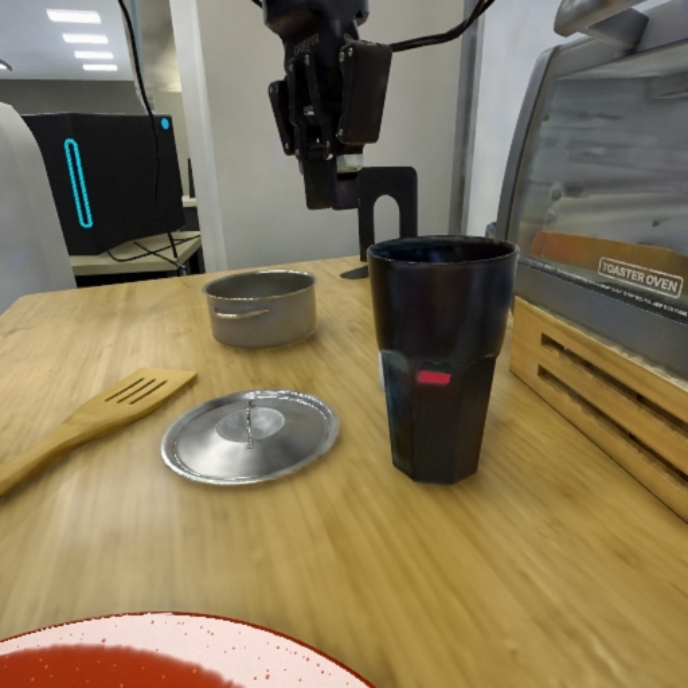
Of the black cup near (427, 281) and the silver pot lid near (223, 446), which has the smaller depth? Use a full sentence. Depth-wise, of the black cup near (427, 281) and the silver pot lid near (223, 446), the nearer is the black cup.
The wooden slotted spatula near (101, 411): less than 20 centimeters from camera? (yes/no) no
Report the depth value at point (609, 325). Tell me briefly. The camera's distance to point (609, 325) comes out to 28.6 centimeters.
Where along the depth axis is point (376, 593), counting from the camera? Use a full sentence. As far as I can tell, point (376, 593) is 21.4 centimeters from the camera.
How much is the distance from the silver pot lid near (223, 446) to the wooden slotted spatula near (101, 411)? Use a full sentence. In the real scene, the silver pot lid near (223, 446) and the wooden slotted spatula near (101, 411) are separated by 11.6 centimeters, point to point.
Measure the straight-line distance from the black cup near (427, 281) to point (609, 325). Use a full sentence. The actual distance between the black cup near (427, 281) and point (609, 325) is close to 13.3 centimeters.
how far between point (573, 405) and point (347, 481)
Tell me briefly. The 3D distance between point (573, 405) and point (347, 481) comes to 16.2 centimeters.
